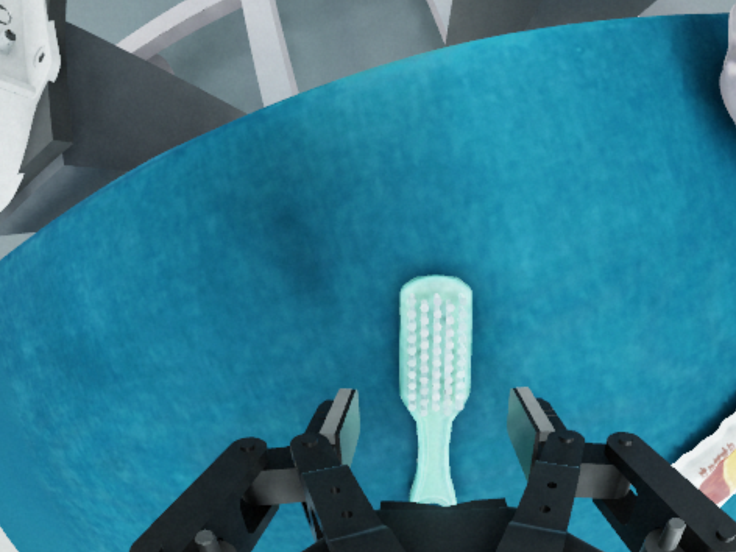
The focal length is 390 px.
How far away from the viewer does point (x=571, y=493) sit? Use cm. 7.1 cm.
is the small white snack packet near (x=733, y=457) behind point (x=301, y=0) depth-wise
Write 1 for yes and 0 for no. 0
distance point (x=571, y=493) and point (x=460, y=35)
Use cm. 55.8 cm.
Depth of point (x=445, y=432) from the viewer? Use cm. 19.7 cm.
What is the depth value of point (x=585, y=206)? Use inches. 6.9 in.
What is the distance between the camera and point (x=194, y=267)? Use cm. 20.9 cm.
